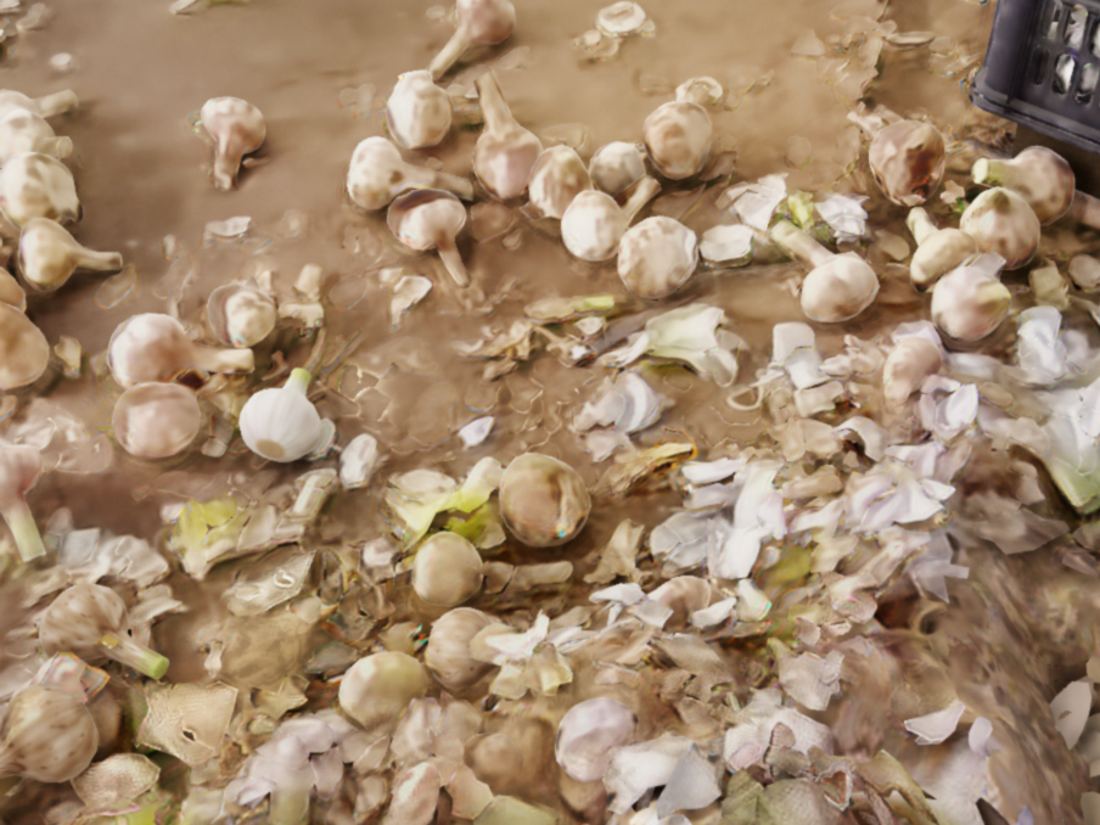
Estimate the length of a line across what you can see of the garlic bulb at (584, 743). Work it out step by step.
Physical size ~ 4.0 cm
Edges: (564, 770), (618, 702)
Apparent size = sqrt((618 - 564)**2 + (770 - 702)**2) = 87 px
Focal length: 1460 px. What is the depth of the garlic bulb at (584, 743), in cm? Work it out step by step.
Depth = focal length * physical size / apparent size = 1460 * 4.0 / 87 = 67.1 cm
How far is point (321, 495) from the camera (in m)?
0.866
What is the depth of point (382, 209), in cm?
104.9
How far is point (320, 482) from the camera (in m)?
0.870
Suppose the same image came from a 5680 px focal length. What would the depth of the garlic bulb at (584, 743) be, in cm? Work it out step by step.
Depth = focal length * physical size / apparent size = 5680 * 4.0 / 87 = 261.1 cm
